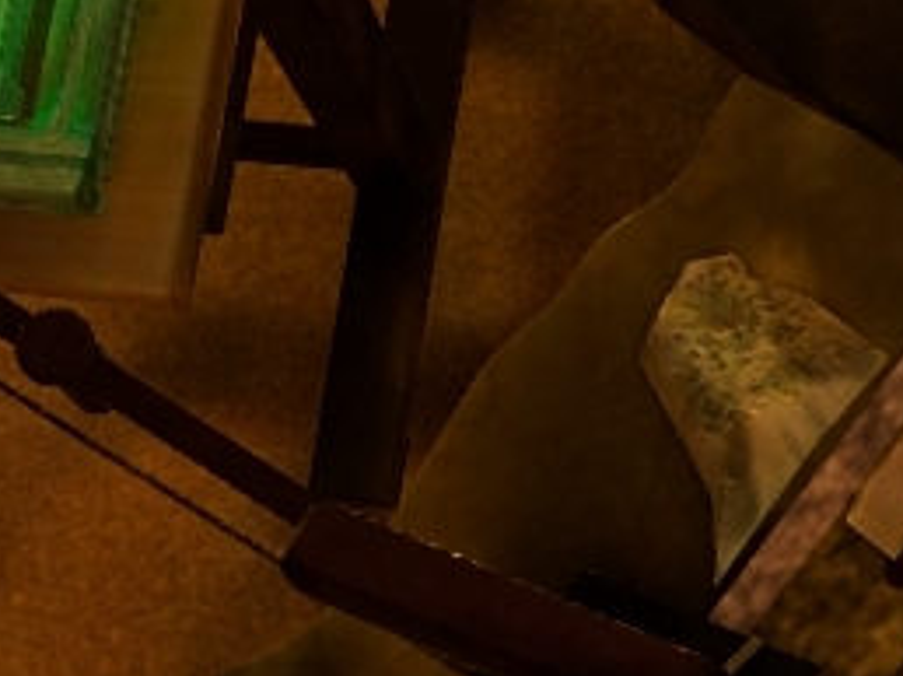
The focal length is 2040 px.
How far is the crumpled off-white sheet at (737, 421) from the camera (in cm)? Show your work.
Actual size: about 11.8 cm
Edges: (643, 350), (797, 467)
Size in pixels = sqrt((797 - 643)^2 + (467 - 350)^2) = 193 px
Depth = focal length * actual size / size in pixels = 2040 * 11.8 / 193 = 124.7 cm
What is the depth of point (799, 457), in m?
1.21
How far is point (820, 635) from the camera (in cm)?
118.5
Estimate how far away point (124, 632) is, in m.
1.89
